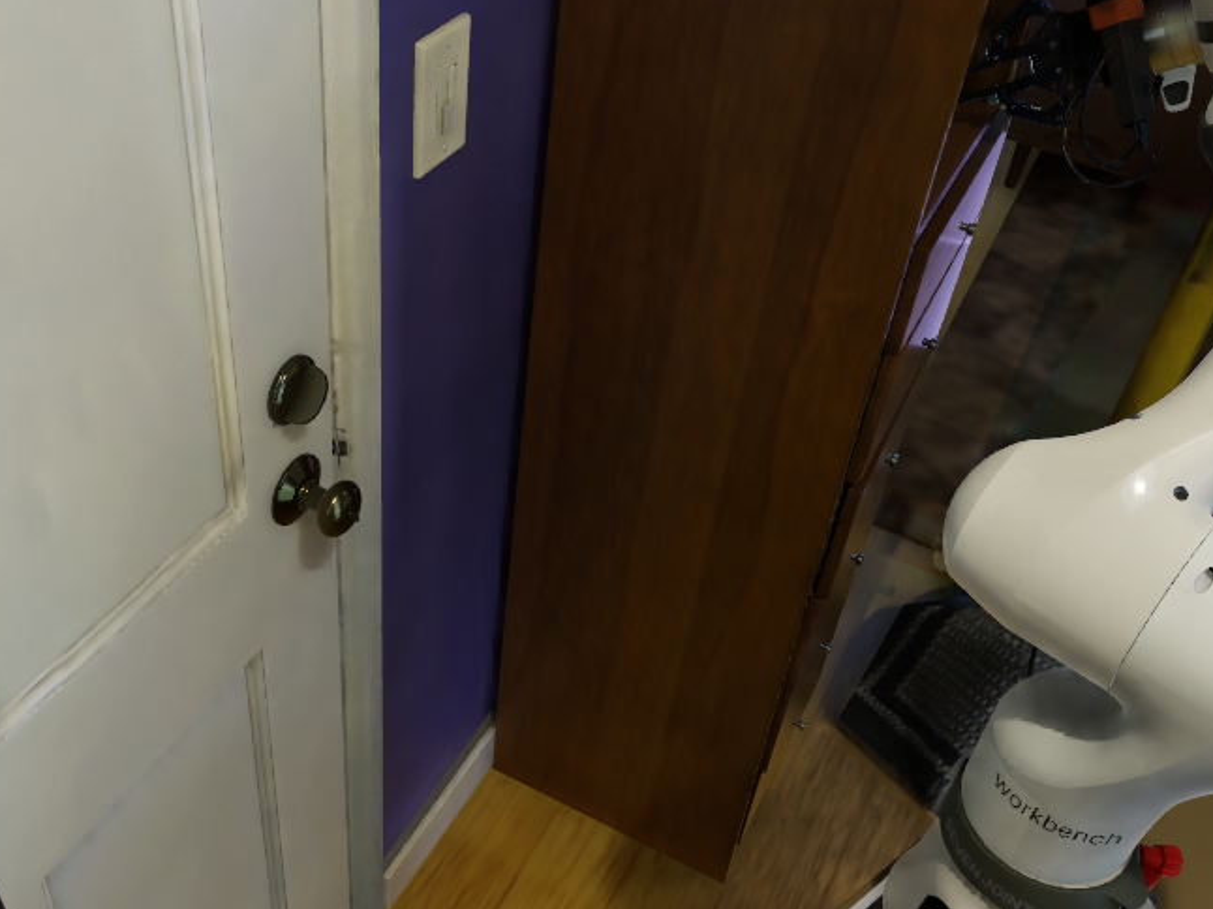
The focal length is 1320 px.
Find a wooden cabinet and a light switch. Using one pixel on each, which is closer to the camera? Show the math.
Wooden cabinet: at (723, 275), depth ~ 134.5 cm
Light switch: at (442, 49), depth ~ 110.9 cm
Compare the depths: 110.9 < 134.5
Closer: light switch
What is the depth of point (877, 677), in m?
2.249
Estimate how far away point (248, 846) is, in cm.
141.5
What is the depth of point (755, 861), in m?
1.991
